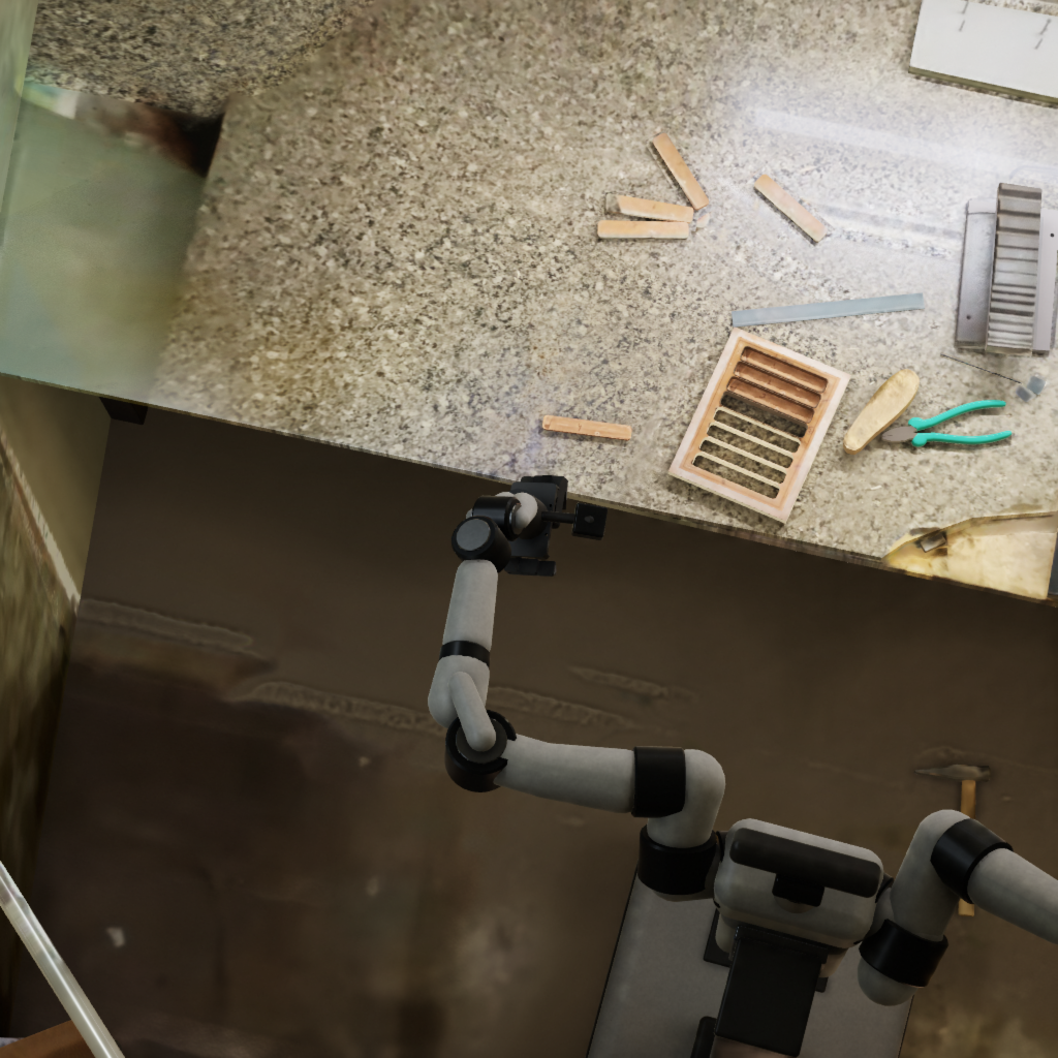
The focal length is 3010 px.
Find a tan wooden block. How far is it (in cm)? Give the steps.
Pixel: (894, 392)
Edges: (843, 448), (916, 375)
Apparent size = sqrt((916 - 843)^2 + (448 - 375)^2) = 103 px
Physical size ≈ 14.8 cm
Distance from the camera = focal length * physical size / apparent size = 3010 * 14.8 / 103 = 432.5 cm
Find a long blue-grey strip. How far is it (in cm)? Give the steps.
Pixel: (871, 306)
Edges: (732, 319), (923, 300)
Apparent size = sqrt((923 - 732)^2 + (319 - 300)^2) = 192 px
Physical size ≈ 27.2 cm
Distance from the camera = focal length * physical size / apparent size = 3010 * 27.2 / 192 = 426.4 cm
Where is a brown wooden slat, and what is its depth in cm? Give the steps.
Pixel: (619, 435)
Edges: (543, 422), (631, 433)
Apparent size = sqrt((631 - 543)^2 + (433 - 422)^2) = 89 px
Physical size ≈ 12.4 cm
Distance from the camera = focal length * physical size / apparent size = 3010 * 12.4 / 89 = 419.4 cm
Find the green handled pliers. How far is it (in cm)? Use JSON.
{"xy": [916, 437], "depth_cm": 420.7}
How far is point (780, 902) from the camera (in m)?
3.663
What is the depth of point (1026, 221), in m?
4.221
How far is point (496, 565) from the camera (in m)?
3.847
